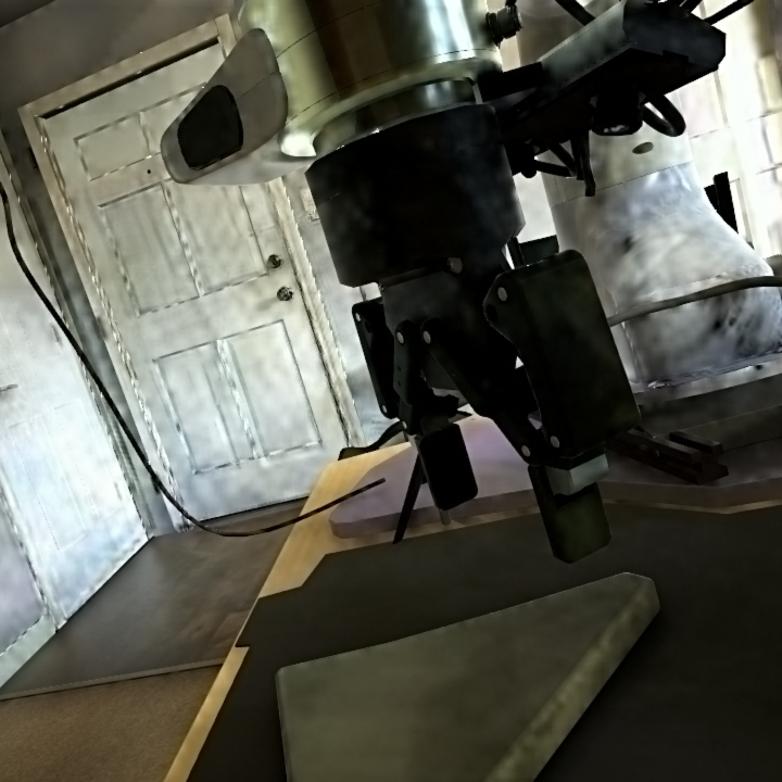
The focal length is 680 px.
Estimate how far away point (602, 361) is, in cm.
20.6
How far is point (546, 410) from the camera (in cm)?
20.7
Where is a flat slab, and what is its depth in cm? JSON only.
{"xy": [526, 706], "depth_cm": 24.9}
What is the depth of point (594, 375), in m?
0.205
